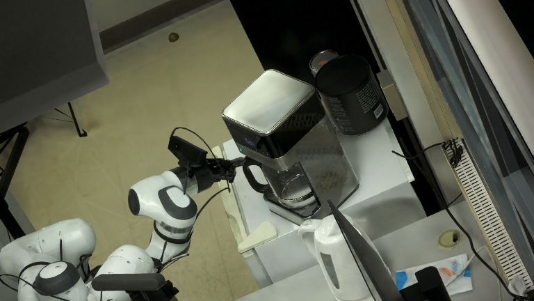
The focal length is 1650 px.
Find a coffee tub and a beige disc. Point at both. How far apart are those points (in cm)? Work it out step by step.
Coffee tub: pixel (373, 105), depth: about 457.6 cm
Beige disc: pixel (445, 241), depth: about 438.0 cm
Offset across the image: about 40.6 cm
Depth offset = 457.6 - 438.0 = 19.6 cm
Straight-line distance = sqrt(offset across the image^2 + depth offset^2) = sqrt(40.6^2 + 19.6^2) = 45.1 cm
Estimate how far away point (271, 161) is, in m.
4.265
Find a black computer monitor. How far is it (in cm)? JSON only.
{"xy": [367, 265], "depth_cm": 367.9}
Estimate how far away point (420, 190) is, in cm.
510.6
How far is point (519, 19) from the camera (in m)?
2.580
